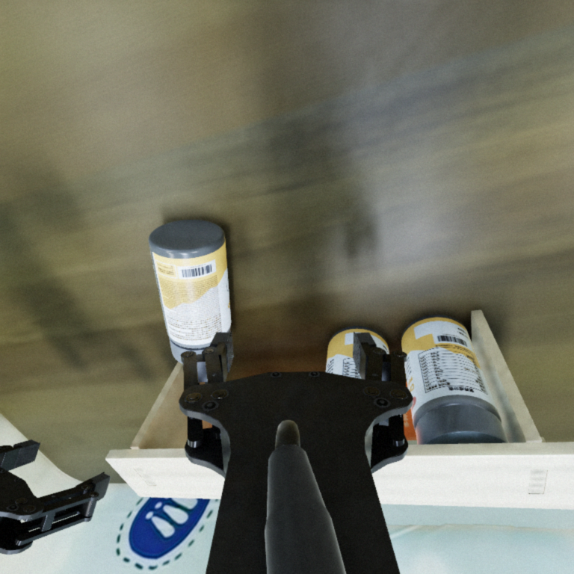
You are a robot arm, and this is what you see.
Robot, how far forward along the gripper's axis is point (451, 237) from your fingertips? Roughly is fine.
Approximately 2 inches.
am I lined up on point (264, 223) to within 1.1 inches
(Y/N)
N
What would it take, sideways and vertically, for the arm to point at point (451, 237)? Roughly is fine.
4 inches right and 2 inches up.
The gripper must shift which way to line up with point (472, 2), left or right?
For point (472, 2), it's right.
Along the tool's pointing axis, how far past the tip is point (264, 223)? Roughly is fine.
That'd be 3 inches.
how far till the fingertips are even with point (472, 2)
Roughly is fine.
Point (472, 2): 1 inch.
